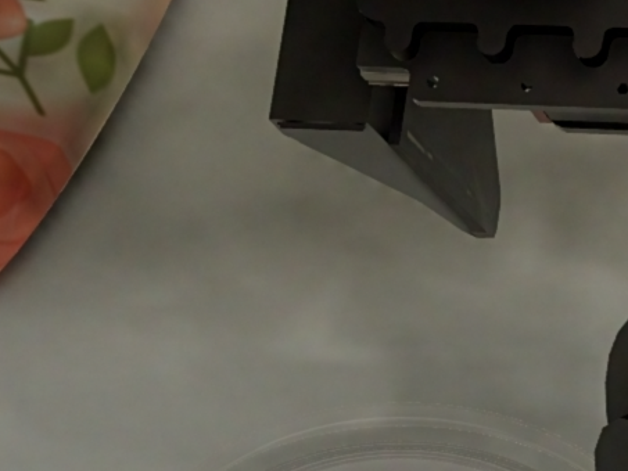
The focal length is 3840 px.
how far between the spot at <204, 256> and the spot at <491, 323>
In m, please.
About 0.076 m.
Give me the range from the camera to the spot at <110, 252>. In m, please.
Close to 0.944 m.
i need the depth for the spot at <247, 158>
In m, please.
Roughly 0.977 m from the viewpoint.
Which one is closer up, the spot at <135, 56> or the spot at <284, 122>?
Pretty sure it's the spot at <284, 122>.
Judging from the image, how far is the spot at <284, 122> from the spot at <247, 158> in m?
Estimated: 0.173 m.
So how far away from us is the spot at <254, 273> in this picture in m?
Its depth is about 0.934 m.
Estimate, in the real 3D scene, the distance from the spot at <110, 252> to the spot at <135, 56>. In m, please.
Straight line: 0.077 m.
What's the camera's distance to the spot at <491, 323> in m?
Around 0.914 m.
